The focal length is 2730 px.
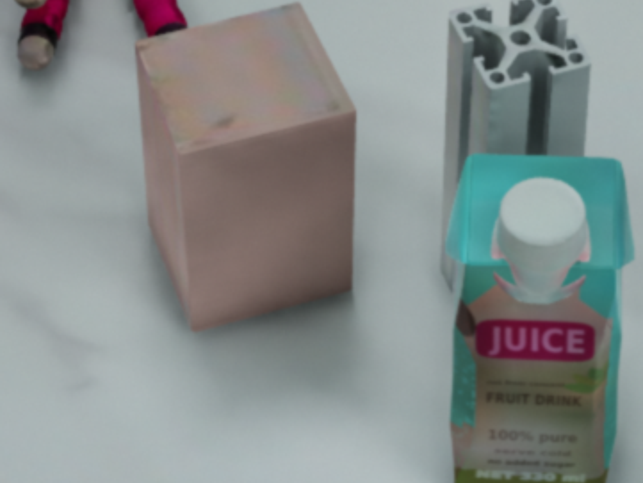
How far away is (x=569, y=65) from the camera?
0.922 m

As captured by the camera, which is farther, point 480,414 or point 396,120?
point 396,120

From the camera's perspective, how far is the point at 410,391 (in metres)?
1.001

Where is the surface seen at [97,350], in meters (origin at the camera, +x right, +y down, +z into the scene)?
(-0.083, 0.040, 1.017)

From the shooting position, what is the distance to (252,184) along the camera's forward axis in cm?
96.9

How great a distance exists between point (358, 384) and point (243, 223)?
0.246ft

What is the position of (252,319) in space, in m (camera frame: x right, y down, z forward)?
(-0.026, 0.029, 1.025)

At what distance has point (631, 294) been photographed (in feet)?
3.374

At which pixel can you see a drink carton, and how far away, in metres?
(508, 337), 0.895 metres

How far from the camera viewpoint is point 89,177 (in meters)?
1.074

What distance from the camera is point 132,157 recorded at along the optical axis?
42.52 inches

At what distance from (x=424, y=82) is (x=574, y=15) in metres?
0.073

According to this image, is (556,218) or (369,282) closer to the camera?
(556,218)

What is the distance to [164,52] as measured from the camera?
0.978m

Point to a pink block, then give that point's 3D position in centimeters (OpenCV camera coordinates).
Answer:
(214, 198), at (-3.8, -1.5, 96.8)

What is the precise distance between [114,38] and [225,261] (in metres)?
0.165

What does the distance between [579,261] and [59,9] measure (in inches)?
12.84

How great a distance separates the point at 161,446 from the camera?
0.987 metres
